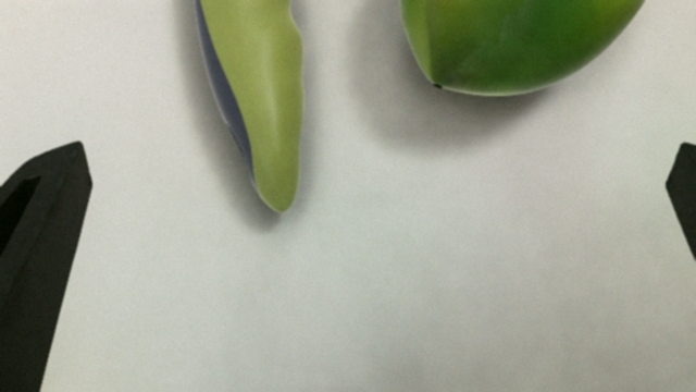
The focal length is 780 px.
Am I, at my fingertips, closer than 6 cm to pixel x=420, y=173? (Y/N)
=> N
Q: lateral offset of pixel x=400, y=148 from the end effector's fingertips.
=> Right by 0.5 in
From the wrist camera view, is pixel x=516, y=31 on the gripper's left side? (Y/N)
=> N
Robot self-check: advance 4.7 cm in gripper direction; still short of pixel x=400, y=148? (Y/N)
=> Y
